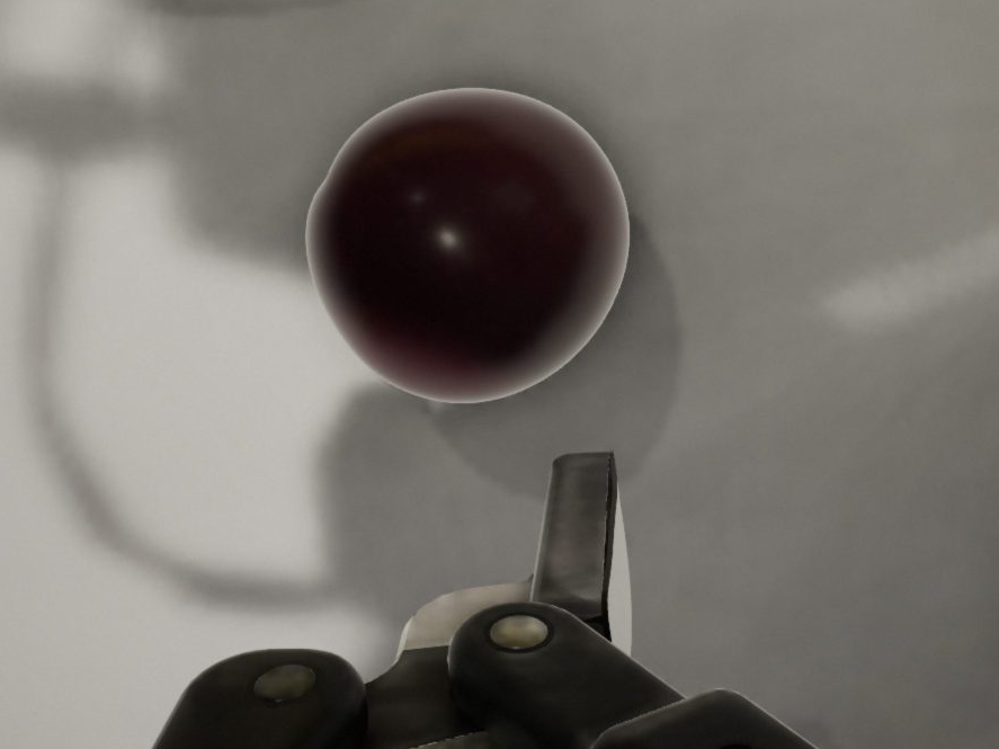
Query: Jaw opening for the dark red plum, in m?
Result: 0.050 metres.
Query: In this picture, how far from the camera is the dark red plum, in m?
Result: 0.208 metres.
